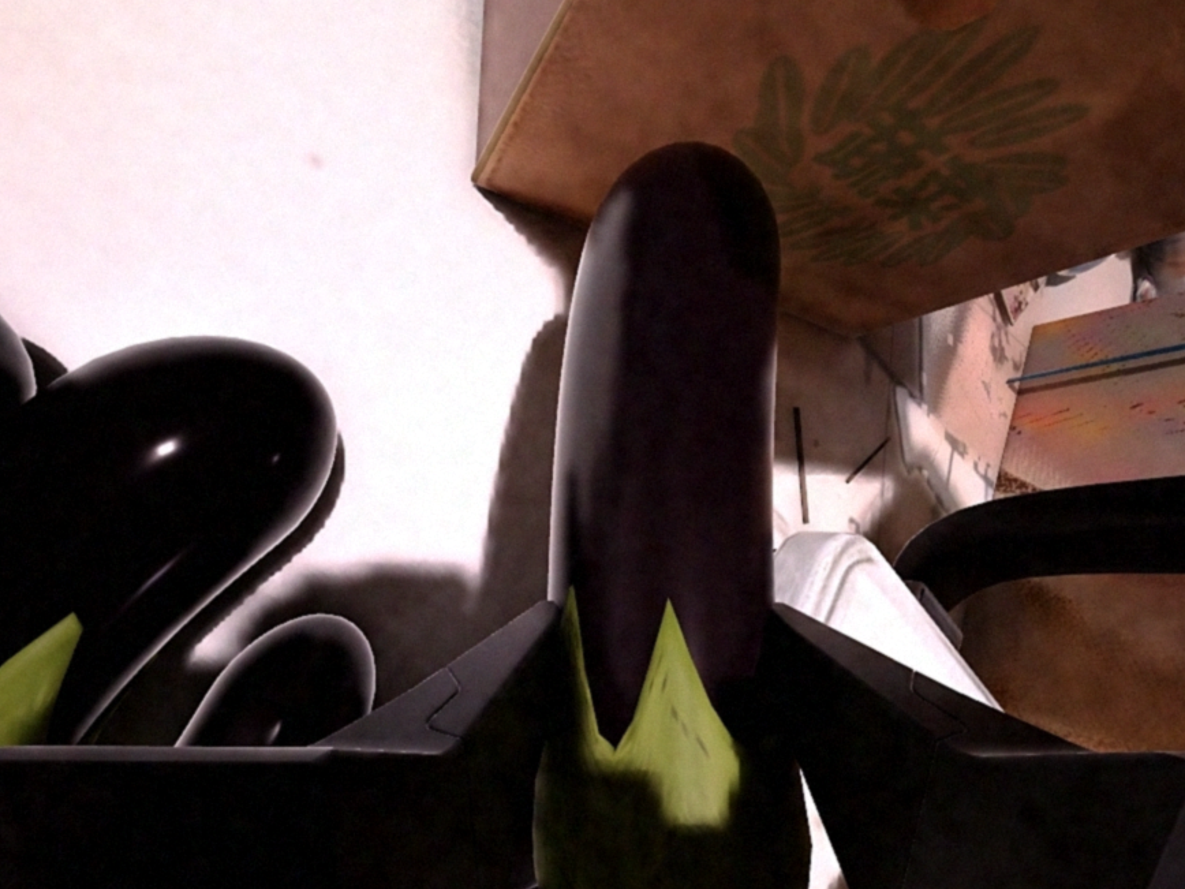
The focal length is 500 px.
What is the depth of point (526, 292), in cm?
23.2
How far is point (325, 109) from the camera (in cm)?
18.9
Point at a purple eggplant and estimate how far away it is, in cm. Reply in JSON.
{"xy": [646, 851], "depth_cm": 7.3}
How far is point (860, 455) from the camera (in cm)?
37.9
